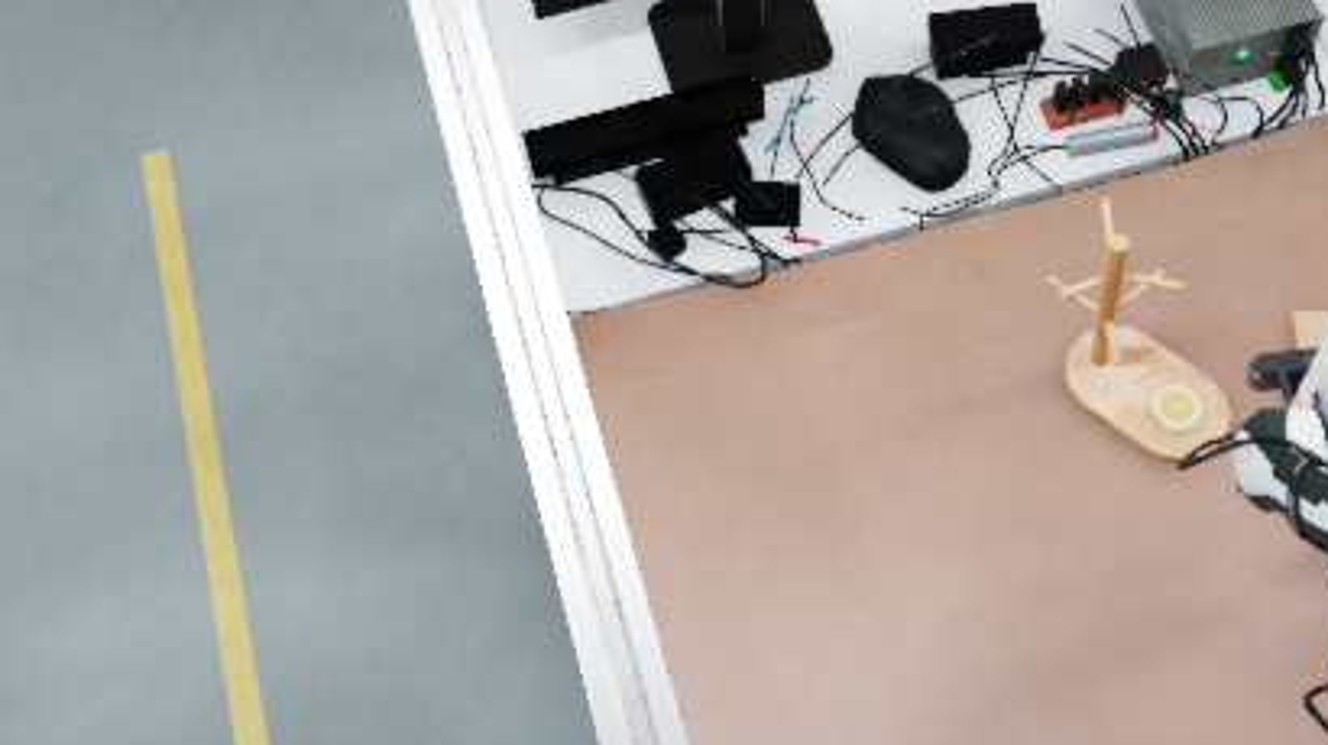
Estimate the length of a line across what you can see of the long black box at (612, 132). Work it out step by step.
Real size ≈ 32.9 cm
Endpoints: (528, 155), (764, 93)
Size in pixels = √((764 − 528)² + (155 − 93)²) = 244 px
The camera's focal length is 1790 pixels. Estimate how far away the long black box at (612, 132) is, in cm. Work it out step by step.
Depth = focal length × real size / size in pixels = 1790 × 32.9 / 244 = 241.4 cm
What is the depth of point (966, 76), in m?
2.523
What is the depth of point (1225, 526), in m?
2.155
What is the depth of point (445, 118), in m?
1.007
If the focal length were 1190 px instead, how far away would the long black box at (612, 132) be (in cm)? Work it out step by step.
Depth = focal length × real size / size in pixels = 1190 × 32.9 / 244 = 160.5 cm
